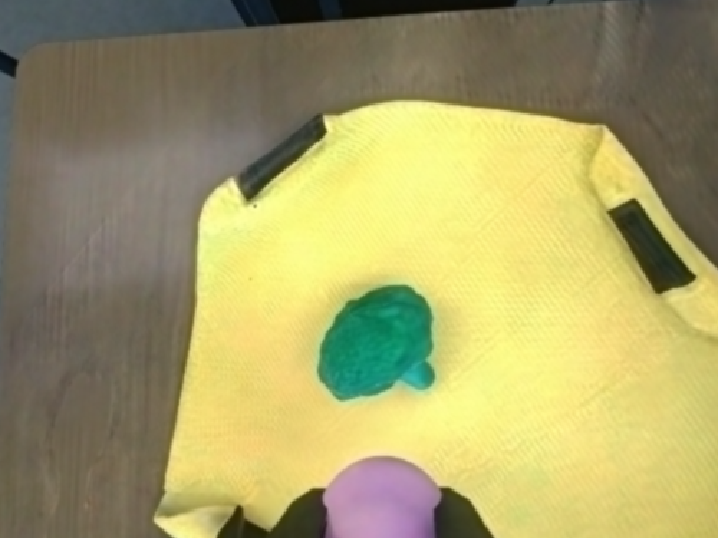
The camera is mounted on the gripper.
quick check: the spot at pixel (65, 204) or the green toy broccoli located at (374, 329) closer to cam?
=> green toy broccoli located at (374, 329)
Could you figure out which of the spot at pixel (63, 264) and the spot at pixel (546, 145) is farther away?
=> spot at pixel (63, 264)
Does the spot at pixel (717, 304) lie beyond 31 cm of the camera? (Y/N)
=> N
